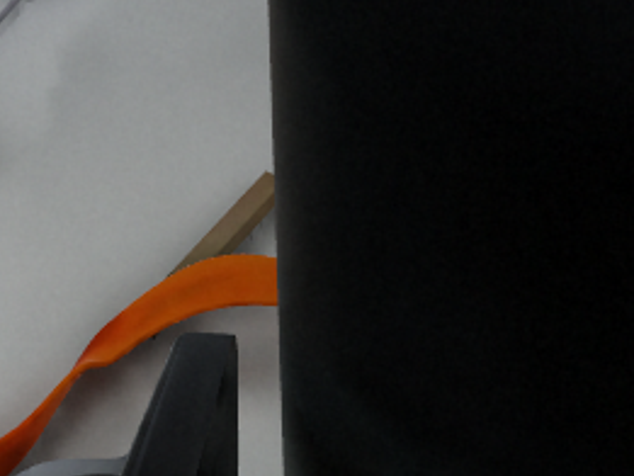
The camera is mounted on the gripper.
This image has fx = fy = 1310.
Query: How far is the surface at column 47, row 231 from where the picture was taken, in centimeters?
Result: 36.2 centimeters
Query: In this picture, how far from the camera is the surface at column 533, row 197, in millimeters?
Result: 96 millimeters
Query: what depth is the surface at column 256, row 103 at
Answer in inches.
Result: 15.8 inches
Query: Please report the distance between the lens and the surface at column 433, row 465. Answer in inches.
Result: 5.0 inches
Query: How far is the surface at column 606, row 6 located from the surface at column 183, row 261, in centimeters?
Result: 26.3 centimeters
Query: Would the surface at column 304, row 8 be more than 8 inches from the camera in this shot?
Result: nope
